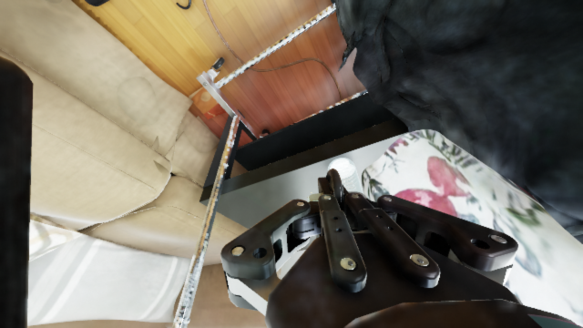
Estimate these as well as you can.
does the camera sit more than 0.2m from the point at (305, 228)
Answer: No.
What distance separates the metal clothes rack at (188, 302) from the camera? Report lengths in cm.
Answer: 34.3cm or so.
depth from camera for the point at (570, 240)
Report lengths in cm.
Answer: It's roughly 16.6cm from the lens.
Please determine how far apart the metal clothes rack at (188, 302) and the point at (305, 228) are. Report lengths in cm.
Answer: Straight line: 36.8cm.
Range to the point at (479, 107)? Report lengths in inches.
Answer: It's about 11.1in away.
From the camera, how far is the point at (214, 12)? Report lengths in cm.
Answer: The point at (214, 12) sits about 58.0cm away.
